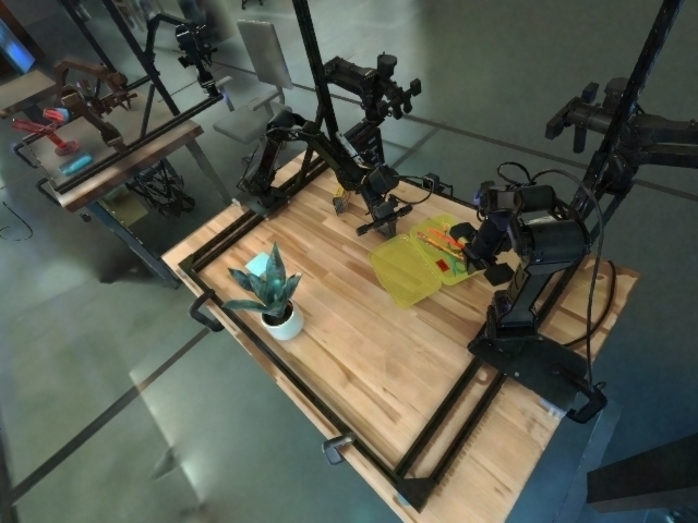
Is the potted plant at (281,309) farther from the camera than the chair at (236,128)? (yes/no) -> no
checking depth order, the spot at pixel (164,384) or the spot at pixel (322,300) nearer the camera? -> spot at pixel (322,300)
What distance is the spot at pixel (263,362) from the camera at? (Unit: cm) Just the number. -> 88.0
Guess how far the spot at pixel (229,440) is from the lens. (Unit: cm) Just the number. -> 157.2
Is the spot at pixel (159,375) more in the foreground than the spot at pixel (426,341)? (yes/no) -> no
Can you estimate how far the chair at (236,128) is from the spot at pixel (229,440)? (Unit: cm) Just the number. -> 201.3
